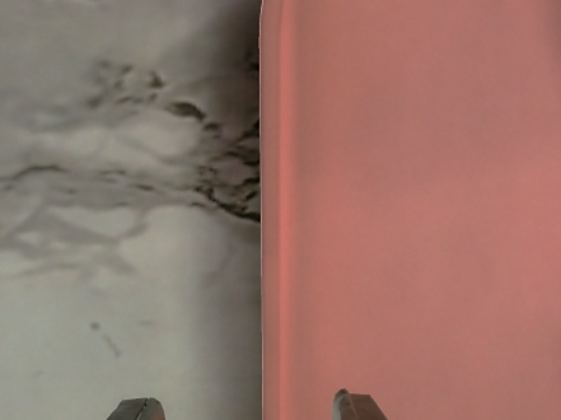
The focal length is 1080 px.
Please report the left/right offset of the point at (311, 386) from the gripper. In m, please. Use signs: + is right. +0.010
